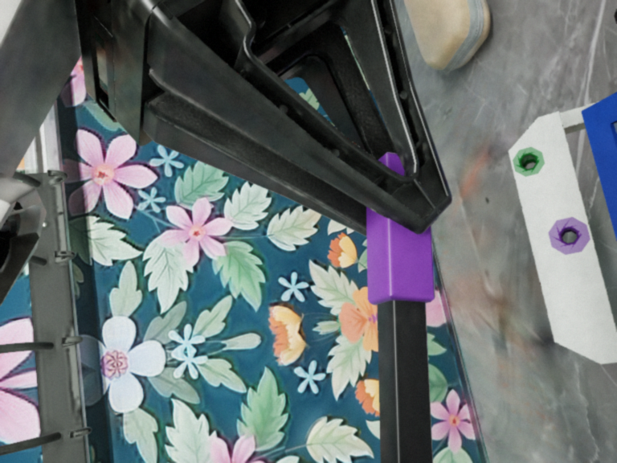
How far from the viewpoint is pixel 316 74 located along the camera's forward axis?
0.168 meters

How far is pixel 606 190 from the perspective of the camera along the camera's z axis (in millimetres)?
225

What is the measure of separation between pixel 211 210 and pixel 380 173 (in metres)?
0.453

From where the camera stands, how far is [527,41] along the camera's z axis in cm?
42.8

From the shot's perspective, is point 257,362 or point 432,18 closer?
point 432,18

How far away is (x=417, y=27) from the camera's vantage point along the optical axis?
0.494 meters

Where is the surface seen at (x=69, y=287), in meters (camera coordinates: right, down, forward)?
(-0.212, 0.050, 0.473)

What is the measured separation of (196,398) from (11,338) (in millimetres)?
176

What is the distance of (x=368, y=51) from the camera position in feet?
0.459

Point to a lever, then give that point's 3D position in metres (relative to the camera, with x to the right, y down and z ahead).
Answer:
(402, 256), at (0.024, 0.006, 0.136)

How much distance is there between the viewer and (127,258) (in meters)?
0.531

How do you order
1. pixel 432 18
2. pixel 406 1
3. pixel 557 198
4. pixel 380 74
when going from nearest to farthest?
pixel 380 74 < pixel 557 198 < pixel 432 18 < pixel 406 1

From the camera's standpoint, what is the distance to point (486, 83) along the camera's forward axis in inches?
18.88

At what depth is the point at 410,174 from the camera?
0.138 meters

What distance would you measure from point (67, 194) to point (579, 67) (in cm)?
46.6

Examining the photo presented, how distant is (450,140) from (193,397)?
360mm

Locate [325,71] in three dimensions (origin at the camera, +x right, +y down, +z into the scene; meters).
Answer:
(0.005, -0.049, 0.163)

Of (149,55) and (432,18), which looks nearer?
(149,55)
